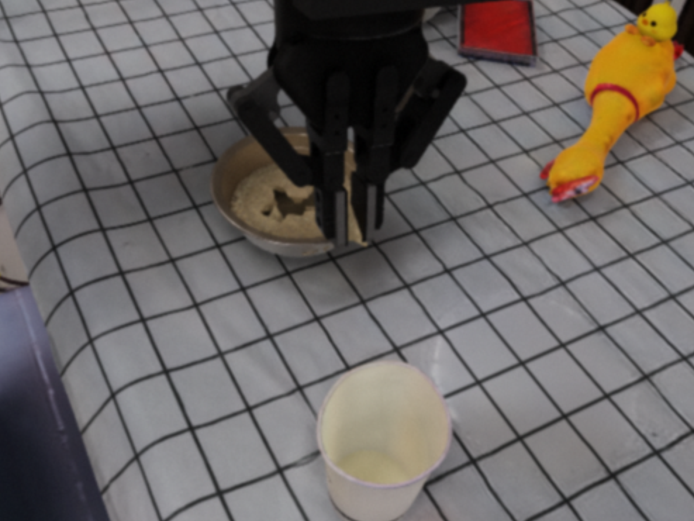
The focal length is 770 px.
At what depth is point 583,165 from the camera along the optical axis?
25.35 inches

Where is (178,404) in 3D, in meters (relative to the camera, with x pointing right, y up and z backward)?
(-0.110, -0.094, -0.498)

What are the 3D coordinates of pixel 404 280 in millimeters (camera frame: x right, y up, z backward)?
(44, -16, -591)

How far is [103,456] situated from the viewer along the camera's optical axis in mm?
498

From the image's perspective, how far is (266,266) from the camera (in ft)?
1.928

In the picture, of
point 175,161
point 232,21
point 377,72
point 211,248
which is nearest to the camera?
point 377,72

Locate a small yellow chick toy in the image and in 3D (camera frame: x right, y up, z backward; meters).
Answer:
[653,31], at (0.292, 0.218, -0.729)

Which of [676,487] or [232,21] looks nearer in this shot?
[676,487]

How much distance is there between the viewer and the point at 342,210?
1.396 feet

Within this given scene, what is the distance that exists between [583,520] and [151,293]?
330 millimetres

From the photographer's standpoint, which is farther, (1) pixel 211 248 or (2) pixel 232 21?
(2) pixel 232 21

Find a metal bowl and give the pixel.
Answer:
(230, 168)

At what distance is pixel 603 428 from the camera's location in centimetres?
51.9

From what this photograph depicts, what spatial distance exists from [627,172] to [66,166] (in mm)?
497

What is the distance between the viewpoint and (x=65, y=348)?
543mm

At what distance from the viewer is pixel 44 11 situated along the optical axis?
2.610ft

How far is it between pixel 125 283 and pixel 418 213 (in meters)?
0.244

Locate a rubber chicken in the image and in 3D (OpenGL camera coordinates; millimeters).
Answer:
(622, 90), at (258, 159, -716)

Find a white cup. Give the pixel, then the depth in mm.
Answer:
(383,427), 471 mm

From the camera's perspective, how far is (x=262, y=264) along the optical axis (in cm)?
58.9

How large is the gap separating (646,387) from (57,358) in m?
0.421
